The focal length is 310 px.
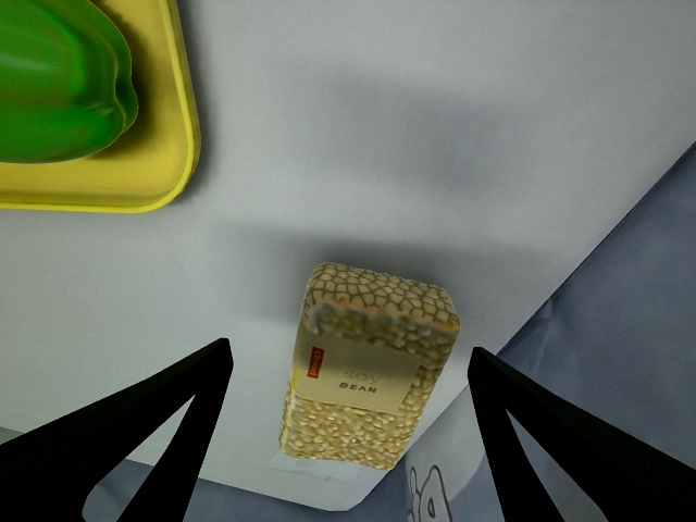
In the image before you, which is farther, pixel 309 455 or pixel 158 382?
pixel 309 455

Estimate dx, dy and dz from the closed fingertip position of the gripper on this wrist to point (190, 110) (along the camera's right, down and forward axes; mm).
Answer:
(-72, -104, 25)

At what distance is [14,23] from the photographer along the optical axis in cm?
10.0

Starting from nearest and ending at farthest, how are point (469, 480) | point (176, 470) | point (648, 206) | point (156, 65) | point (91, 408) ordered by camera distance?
point (91, 408), point (176, 470), point (156, 65), point (648, 206), point (469, 480)

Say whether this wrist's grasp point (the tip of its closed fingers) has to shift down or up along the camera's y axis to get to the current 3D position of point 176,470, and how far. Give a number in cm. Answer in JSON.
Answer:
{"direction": "down", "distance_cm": 2.5}

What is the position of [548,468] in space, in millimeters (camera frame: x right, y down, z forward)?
(127, 131, 195)

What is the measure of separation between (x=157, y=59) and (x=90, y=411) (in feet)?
0.50

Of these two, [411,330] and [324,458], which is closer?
[411,330]

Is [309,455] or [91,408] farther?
[309,455]

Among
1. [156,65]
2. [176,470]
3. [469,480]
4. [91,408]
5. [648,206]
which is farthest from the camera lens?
[469,480]

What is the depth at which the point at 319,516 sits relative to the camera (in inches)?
13.77

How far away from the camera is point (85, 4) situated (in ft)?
0.39

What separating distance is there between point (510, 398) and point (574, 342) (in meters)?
0.15

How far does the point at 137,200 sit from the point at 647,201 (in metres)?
0.28

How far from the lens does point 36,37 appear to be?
10.3 centimetres

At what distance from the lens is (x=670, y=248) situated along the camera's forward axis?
0.510 feet

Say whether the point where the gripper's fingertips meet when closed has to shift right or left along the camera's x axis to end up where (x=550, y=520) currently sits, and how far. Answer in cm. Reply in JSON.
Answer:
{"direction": "right", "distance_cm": 5.3}

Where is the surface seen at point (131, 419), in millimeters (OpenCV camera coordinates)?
(-47, 34, 66)

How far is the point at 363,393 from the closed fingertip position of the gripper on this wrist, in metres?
0.09

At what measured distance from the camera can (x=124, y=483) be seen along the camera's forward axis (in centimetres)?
32.3

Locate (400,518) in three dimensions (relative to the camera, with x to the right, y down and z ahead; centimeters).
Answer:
(5.2, 25.2, 30.2)

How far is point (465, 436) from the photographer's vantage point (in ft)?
0.80

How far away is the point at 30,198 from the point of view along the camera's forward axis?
168 mm

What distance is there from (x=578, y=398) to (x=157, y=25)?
0.30 metres

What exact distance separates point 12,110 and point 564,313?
296 mm

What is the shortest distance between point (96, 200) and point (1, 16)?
0.09 meters

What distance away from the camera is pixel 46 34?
104 mm
